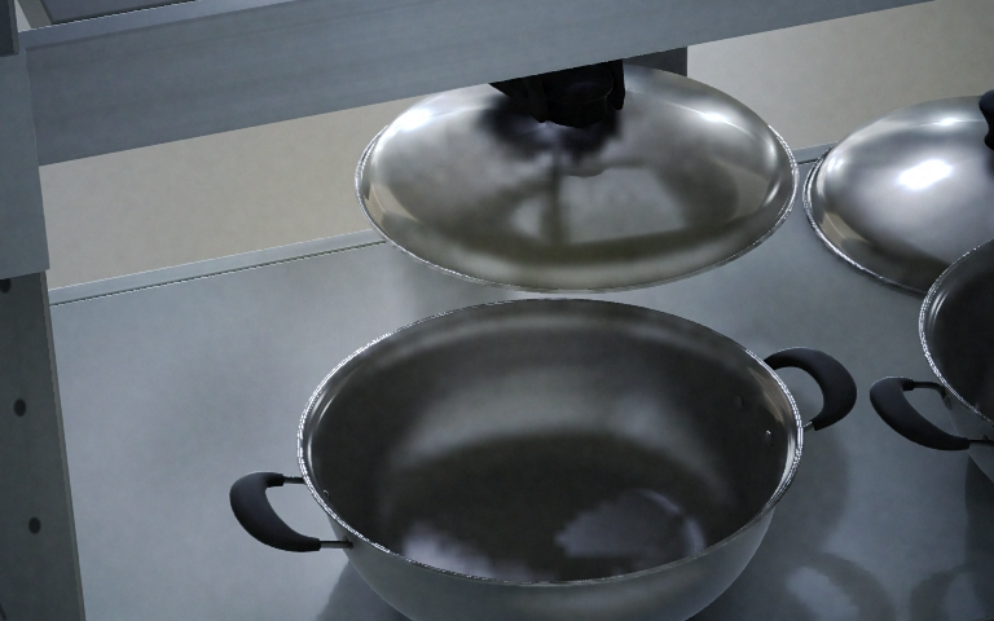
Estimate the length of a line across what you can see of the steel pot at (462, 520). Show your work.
Real size ≈ 25.3 cm
Edge pixels: (298, 459), (801, 459)
Apparent size = 801 - 298 = 503 px
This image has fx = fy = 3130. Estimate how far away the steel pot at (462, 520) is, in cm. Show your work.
Distance = focal length · real size / apparent size = 3130 · 25.3 / 503 = 157.4 cm
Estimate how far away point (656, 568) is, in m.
1.48
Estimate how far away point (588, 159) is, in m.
1.68
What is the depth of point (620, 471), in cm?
167.7
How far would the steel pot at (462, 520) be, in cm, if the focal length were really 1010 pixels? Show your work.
Distance = focal length · real size / apparent size = 1010 · 25.3 / 503 = 50.8 cm
